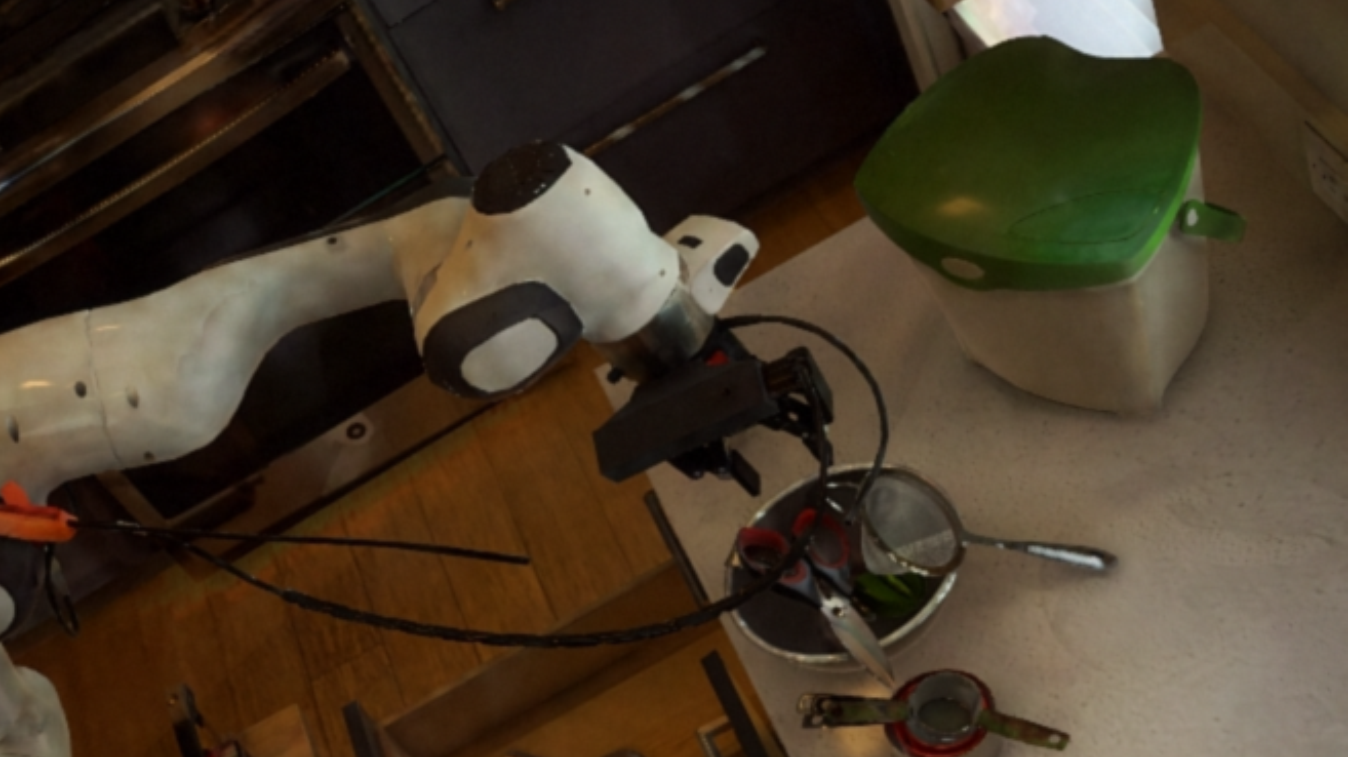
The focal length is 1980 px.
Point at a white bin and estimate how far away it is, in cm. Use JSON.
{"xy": [1074, 255], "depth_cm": 149.1}
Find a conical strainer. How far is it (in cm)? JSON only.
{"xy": [901, 511], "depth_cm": 158.3}
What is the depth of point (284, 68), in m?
2.776
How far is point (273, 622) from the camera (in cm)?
331.2
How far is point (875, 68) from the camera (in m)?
3.177
